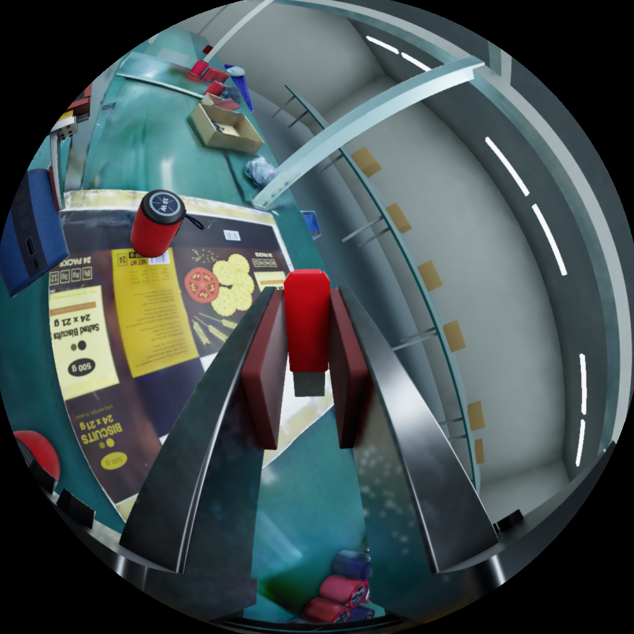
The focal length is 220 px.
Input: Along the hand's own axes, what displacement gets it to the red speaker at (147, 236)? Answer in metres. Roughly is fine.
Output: Move 0.23 m to the left, 0.03 m up and 0.21 m forward.
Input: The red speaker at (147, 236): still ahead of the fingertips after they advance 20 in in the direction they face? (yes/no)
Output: No
